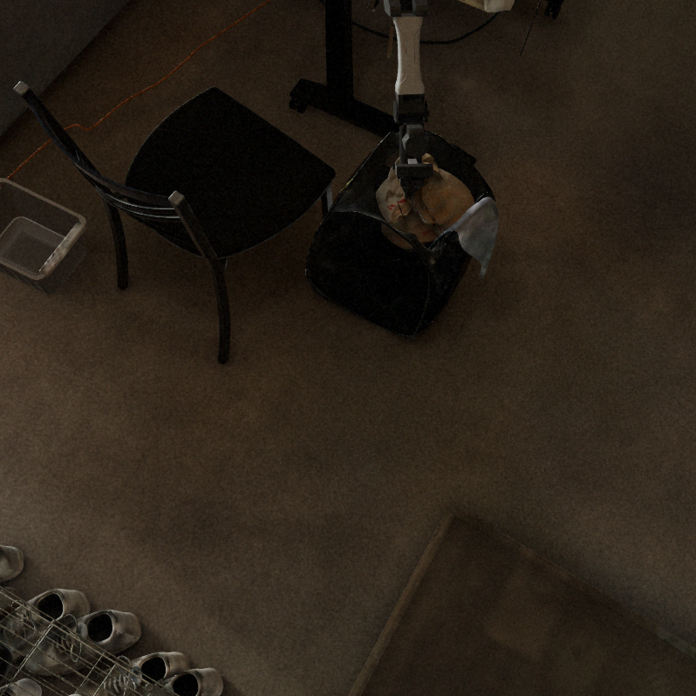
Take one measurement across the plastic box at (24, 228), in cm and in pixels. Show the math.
True span ≈ 25.0 cm
Edge pixels: (3, 272), (41, 196)
Span in pixels = sqrt((41 - 3)^2 + (272 - 196)^2) = 85 px
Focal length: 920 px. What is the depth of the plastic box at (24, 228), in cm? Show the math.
Distance = focal length * true span / span in pixels = 920 * 25.0 / 85 = 270.6 cm
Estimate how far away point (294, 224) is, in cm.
296.4
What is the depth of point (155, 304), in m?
2.79
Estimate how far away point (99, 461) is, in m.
2.57
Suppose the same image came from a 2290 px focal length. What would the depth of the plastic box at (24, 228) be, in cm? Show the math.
Distance = focal length * true span / span in pixels = 2290 * 25.0 / 85 = 673.5 cm
